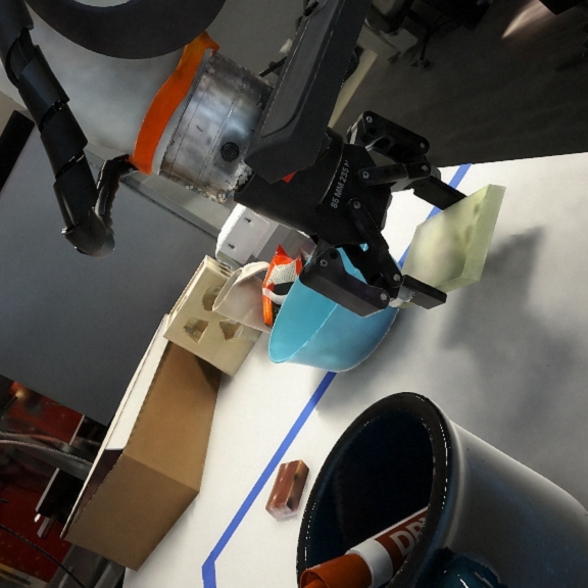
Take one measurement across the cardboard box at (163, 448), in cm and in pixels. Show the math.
True span: about 15.0 cm
Opposite edges: (111, 425), (204, 467)
Apparent span = sqrt((204 - 111)^2 + (467 - 425)^2) = 102 px
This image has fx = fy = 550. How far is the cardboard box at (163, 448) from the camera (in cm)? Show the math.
Distance = focal length * true span / apparent span = 550 * 15.0 / 102 = 80.9 cm
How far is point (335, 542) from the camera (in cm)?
26.5
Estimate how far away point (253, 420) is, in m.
0.728
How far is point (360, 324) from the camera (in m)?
0.495
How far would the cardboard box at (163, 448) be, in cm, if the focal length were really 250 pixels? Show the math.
Distance = focal length * true span / apparent span = 250 * 15.0 / 102 = 36.8 cm
